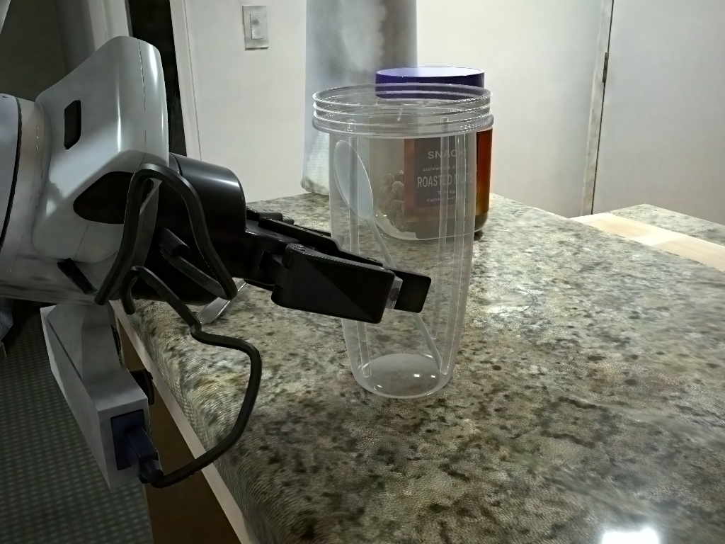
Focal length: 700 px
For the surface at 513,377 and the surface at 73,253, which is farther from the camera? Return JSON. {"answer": "surface at 513,377"}
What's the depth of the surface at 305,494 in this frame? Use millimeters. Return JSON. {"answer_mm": 365}
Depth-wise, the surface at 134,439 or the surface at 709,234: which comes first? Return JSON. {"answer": "surface at 134,439"}
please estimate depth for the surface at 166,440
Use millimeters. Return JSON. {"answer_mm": 917}
